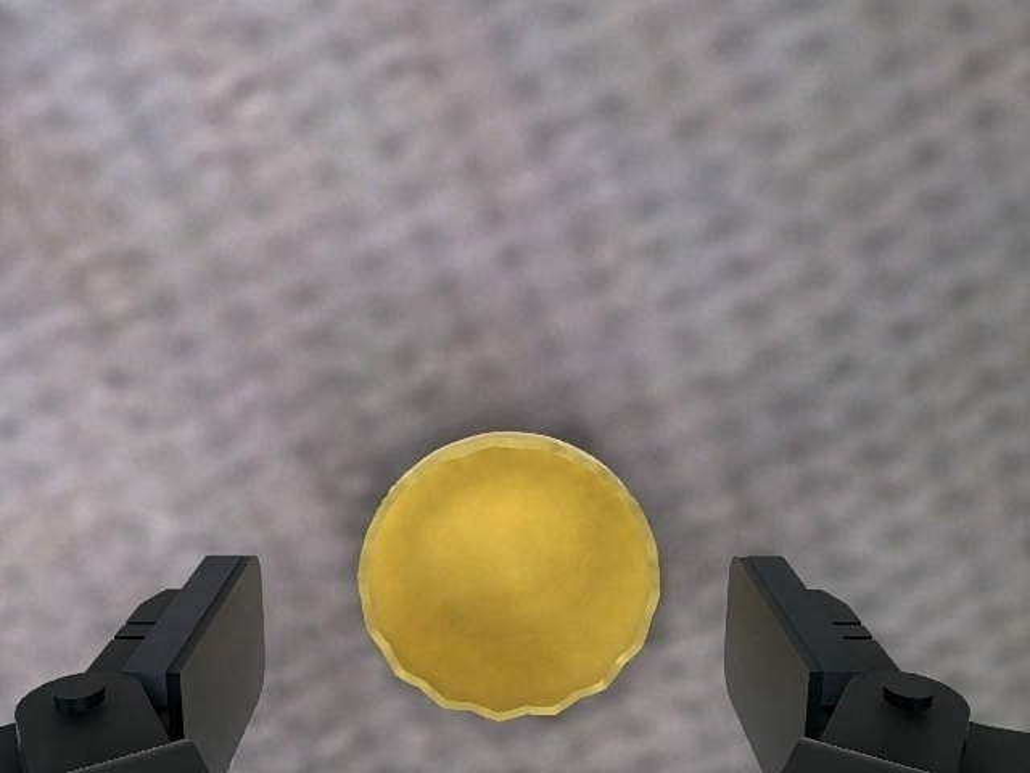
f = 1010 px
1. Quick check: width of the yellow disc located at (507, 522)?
47 mm
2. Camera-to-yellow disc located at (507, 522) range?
173 mm
